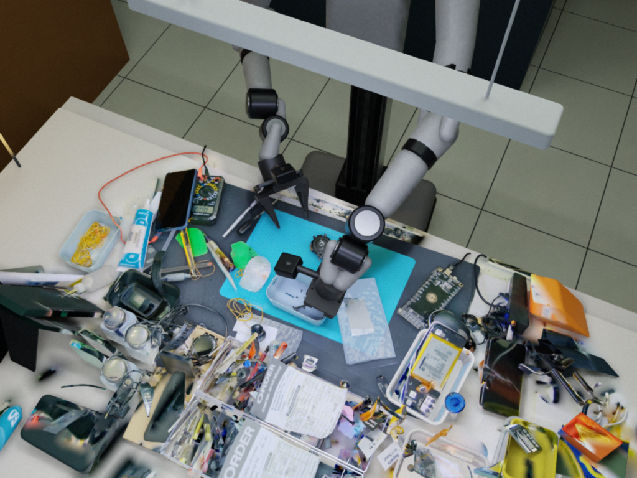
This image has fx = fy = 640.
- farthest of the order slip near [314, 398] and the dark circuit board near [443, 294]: dark circuit board
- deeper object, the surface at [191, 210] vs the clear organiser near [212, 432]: surface at [191, 210]
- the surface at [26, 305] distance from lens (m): 1.12
